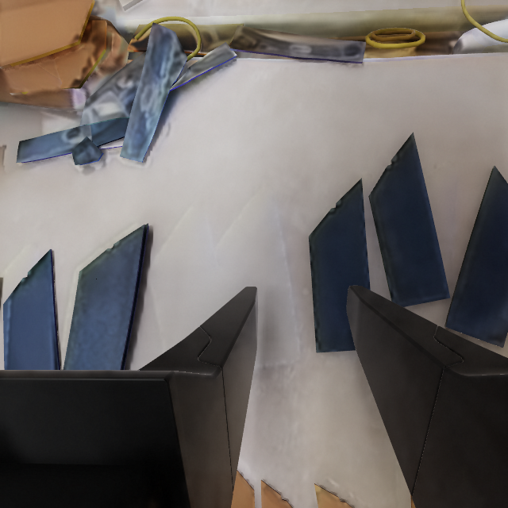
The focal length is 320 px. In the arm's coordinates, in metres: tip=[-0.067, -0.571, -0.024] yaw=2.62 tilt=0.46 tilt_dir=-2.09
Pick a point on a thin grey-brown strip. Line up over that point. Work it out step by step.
Thin grey-brown strip: pixel (261, 46)
Where the gripper would land: (297, 297)
Gap right in the picture ≈ -0.014 m
Gap up in the picture ≈ 0.106 m
Picture right, in the arm's axes = (cos(yaw), sin(yaw)) = (cos(2.62), sin(2.62)) = (-0.867, 0.498)
Picture up, in the arm's axes = (-sin(yaw), cos(yaw)) = (-0.498, -0.867)
Move = gap right × picture right + gap up × picture up = -0.014 × (-0.867, 0.498) + 0.106 × (-0.498, -0.867) = (-0.041, -0.099) m
New position = tip + move = (-0.067, -0.571) + (-0.041, -0.099) = (-0.108, -0.670) m
Distance to move = √((-0.041)² + (-0.099)²) = 0.107 m
Lined up already (within 0.02 m)? 0.107 ≥ 0.02, so no
